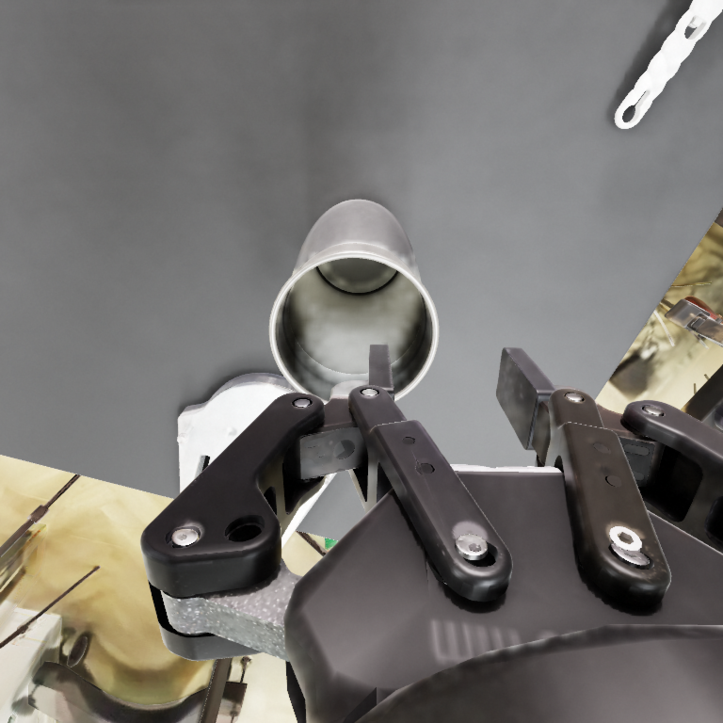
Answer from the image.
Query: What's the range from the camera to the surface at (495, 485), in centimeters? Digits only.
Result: 9.1
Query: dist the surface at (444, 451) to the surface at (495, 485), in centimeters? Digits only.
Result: 44.3
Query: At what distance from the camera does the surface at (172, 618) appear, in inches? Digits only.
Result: 3.0
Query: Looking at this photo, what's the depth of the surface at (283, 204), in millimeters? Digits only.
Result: 403
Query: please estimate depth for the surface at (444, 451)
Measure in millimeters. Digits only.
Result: 521
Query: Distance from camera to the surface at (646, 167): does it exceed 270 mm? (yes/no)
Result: yes
